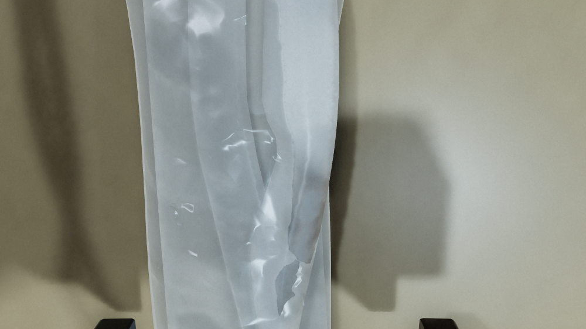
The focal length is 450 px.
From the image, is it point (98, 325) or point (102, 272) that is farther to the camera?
point (102, 272)

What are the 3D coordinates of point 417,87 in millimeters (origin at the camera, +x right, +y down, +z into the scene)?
(30, -19, 108)

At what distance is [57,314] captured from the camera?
0.126m

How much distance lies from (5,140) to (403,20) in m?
0.101

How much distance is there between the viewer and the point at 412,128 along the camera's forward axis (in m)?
0.111

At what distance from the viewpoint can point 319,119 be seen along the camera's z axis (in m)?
0.098

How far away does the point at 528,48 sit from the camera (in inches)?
4.15

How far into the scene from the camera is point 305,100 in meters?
0.096

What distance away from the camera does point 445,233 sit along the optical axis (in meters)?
0.118

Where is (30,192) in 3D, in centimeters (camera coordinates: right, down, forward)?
(-6.7, 0.7, 11.7)

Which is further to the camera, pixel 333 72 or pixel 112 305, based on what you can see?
pixel 112 305

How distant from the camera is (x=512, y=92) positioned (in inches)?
4.26

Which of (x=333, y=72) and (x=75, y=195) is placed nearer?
(x=333, y=72)

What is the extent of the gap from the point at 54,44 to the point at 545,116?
119 mm

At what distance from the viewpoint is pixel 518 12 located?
0.103m

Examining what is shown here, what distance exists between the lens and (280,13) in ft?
0.306

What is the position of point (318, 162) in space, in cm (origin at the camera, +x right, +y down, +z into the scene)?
(0.6, 0.0, 10.0)

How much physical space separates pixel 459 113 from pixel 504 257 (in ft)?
0.135

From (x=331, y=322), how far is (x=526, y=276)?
0.053 meters

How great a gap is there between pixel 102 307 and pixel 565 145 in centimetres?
12.8

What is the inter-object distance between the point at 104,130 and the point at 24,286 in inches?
1.97
